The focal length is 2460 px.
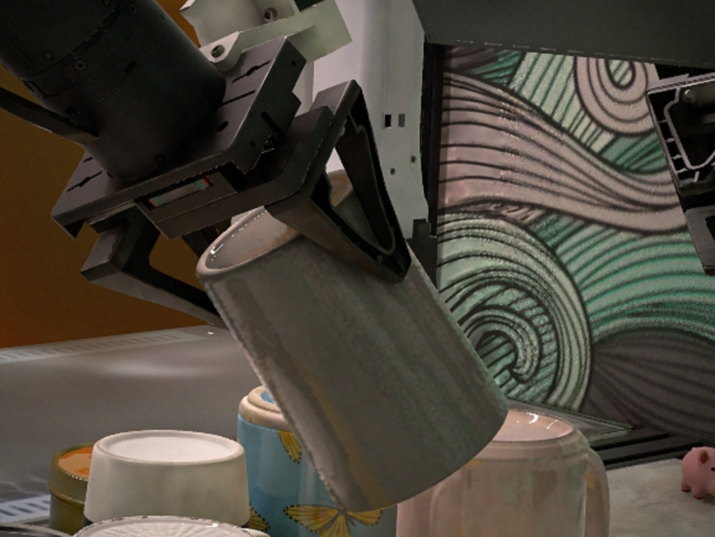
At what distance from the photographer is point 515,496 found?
1076 millimetres

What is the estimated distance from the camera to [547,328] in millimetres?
1752

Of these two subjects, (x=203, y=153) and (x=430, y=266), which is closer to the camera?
(x=203, y=153)

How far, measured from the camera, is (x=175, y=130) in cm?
90.1

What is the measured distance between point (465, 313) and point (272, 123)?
0.92 metres

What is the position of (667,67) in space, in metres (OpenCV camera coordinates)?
(0.138, -0.089, 1.095)

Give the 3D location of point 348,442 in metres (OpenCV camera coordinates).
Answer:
(-0.004, 0.068, 0.954)

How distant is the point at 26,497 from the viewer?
1413 mm

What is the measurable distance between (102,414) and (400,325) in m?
0.72

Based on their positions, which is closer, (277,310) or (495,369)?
(277,310)

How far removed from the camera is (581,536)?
3.631 feet

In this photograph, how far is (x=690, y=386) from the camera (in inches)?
65.24

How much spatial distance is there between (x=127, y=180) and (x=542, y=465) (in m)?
0.26

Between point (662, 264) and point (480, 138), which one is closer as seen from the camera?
point (662, 264)

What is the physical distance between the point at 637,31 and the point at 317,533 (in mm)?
656

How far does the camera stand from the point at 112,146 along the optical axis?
90.4 cm

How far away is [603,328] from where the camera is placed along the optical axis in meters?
1.71
